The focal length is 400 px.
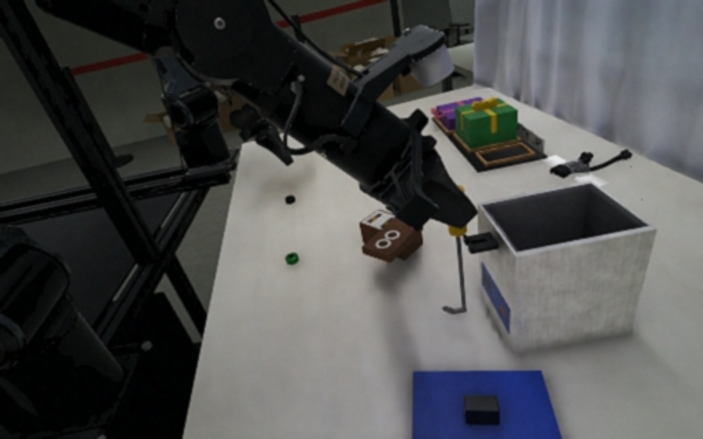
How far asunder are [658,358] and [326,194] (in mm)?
526

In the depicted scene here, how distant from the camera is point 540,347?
37.6 centimetres

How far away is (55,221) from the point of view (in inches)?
34.22

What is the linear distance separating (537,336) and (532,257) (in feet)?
0.316

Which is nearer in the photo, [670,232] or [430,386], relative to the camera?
[430,386]

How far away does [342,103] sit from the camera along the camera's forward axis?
0.867 feet

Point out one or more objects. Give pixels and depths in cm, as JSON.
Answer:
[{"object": "tray", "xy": [494, 157], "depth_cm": 71.9}, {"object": "yellow knob", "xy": [463, 232], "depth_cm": 34.8}, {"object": "light grey box", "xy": [562, 255], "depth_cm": 32.0}, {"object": "wooden box", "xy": [396, 233], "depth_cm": 49.9}]

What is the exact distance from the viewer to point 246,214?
2.378 feet

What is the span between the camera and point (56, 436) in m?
0.352

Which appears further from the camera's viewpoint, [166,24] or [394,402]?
[394,402]

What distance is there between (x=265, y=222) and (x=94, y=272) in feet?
0.949

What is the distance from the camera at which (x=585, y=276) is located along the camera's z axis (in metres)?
0.333

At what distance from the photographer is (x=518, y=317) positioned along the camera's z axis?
1.156 ft

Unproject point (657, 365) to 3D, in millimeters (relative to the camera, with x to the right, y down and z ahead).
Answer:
(263, 126, 343)

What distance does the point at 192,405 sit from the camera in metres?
0.398

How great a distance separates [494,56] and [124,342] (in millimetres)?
1031

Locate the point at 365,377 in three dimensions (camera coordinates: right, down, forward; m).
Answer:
(0.014, 0.154, 0.387)
